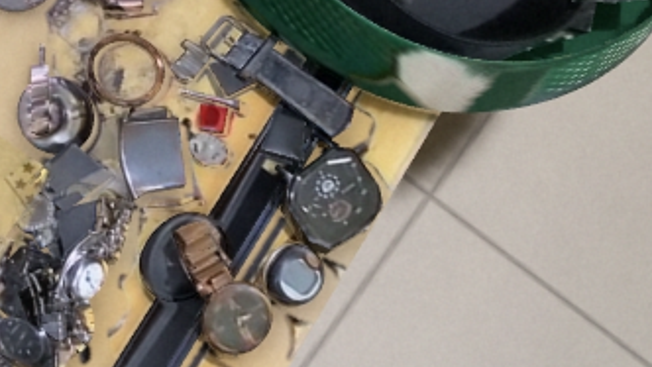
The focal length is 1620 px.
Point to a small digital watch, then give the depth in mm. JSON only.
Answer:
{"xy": [287, 277], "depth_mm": 748}

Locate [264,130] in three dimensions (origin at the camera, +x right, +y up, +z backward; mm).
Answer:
(-29, 25, -771)

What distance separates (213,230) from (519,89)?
163 millimetres

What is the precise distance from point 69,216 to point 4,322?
0.059 metres

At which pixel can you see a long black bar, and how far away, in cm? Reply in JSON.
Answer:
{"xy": [163, 346], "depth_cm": 73.2}

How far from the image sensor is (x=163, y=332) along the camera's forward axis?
734 millimetres

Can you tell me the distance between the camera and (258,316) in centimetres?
73.7

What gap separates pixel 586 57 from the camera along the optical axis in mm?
773

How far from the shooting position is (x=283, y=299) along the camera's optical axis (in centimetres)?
74.4

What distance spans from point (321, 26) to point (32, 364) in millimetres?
207

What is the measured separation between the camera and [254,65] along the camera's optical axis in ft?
2.548

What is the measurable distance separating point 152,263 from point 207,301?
0.101 feet

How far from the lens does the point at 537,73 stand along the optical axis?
2.527 ft

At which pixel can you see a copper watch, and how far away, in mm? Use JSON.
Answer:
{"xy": [238, 301], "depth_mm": 737}

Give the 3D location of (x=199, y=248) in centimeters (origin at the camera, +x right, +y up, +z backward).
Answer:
(-5.8, -3.0, -74.0)

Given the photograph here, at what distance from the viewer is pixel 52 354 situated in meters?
0.705

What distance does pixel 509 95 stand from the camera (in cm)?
78.9
